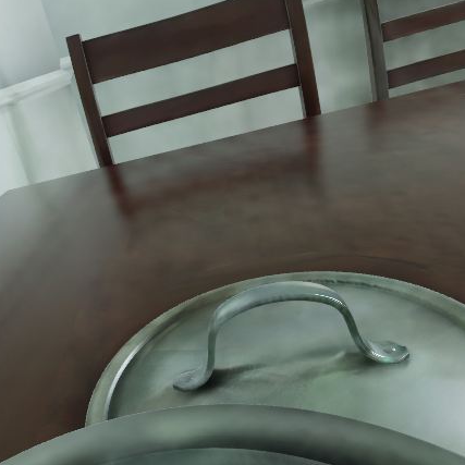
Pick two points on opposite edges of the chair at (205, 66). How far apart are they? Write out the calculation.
Physical size ≈ 40.6 cm
Edge pixels: (80, 98), (309, 41)
Apparent size = √((309 - 80)² + (98 - 41)²) = 236 px
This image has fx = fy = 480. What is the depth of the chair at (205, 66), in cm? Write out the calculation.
Depth = focal length · physical size / apparent size = 480 · 40.6 / 236 = 82.6 cm
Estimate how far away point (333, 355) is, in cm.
21.7
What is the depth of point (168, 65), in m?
1.197
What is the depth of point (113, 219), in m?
0.499
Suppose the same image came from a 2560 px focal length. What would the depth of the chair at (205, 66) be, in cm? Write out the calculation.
Depth = focal length · physical size / apparent size = 2560 · 40.6 / 236 = 440.4 cm
